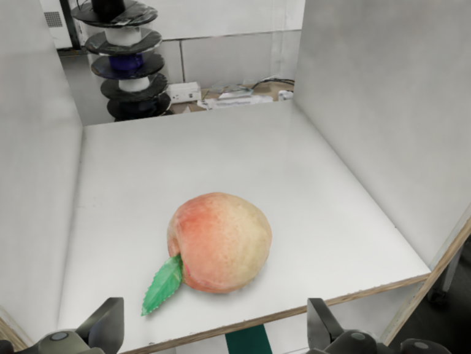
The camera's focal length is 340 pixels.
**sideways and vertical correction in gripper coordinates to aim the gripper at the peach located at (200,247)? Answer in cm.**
The gripper should go 1.4 centimeters left and 2.0 centimeters up.

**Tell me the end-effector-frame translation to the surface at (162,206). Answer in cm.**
The hand-frame displacement from the fingertips to the surface at (162,206) is 6.2 centimeters left, 3.5 centimeters up and 15.6 centimeters forward.

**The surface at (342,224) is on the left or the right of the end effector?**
Right, judging by the image.

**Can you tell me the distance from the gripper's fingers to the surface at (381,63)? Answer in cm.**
24.2 centimeters away.

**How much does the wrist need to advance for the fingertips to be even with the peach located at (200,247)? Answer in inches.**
Around 1.8 inches forward.

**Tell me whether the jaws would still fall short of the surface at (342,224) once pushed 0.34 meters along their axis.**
no

